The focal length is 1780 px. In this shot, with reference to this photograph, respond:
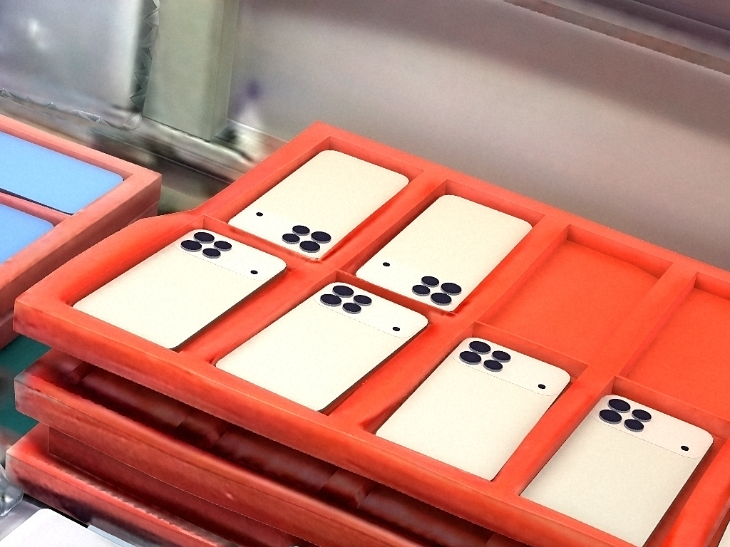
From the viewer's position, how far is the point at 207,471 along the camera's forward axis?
110.4cm

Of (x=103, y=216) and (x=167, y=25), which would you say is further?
(x=167, y=25)

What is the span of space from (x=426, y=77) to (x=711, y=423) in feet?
1.42

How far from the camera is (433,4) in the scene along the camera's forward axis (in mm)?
1426

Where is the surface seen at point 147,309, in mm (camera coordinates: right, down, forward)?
(-141, 23, 1157)

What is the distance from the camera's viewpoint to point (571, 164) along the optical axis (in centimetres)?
143.2

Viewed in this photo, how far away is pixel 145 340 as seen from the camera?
3.655 feet

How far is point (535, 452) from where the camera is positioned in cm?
107.1

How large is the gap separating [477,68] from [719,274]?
26.4 cm

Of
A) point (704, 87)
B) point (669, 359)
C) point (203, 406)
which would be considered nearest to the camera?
point (203, 406)

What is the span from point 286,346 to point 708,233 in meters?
0.42

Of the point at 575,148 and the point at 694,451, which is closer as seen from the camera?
the point at 694,451

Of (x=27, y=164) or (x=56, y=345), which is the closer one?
(x=56, y=345)

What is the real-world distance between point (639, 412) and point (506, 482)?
0.15 m

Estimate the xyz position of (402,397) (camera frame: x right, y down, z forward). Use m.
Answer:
(0.024, 0.078, 1.121)

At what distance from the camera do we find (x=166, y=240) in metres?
1.24

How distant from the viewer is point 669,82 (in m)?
1.36

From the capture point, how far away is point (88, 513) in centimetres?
116.8

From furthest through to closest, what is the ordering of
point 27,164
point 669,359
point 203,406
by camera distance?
point 27,164 → point 669,359 → point 203,406

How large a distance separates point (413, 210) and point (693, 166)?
22.6cm

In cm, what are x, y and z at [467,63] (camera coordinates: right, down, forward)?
(8.3, -17.0, 143.6)

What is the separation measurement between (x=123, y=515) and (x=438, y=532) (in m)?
0.21

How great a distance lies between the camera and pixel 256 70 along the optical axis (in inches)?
60.42
